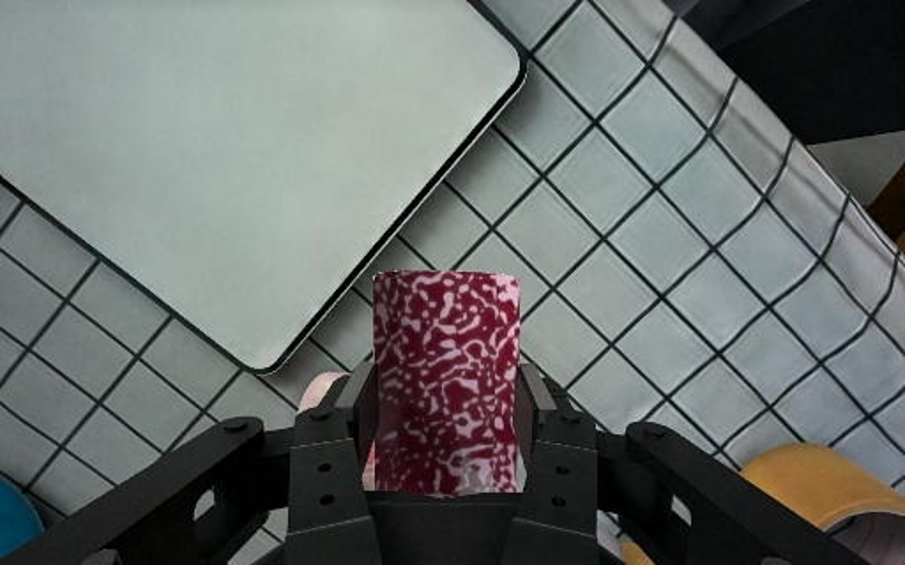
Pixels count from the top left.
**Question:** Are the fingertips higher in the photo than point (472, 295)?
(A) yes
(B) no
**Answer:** B

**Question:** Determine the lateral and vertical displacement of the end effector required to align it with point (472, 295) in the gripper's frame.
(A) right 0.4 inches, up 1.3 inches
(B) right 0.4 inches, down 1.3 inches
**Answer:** A

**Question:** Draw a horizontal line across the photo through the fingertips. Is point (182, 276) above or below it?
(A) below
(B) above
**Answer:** B

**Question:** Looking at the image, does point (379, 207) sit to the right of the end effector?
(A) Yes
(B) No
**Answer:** B

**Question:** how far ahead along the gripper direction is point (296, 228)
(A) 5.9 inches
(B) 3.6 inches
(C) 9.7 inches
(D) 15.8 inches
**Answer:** B

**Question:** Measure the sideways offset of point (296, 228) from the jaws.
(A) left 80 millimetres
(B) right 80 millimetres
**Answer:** A

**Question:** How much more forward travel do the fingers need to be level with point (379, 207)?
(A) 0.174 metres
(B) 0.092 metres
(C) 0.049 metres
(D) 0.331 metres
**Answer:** B

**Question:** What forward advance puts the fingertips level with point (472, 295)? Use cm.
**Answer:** 0.5 centimetres.

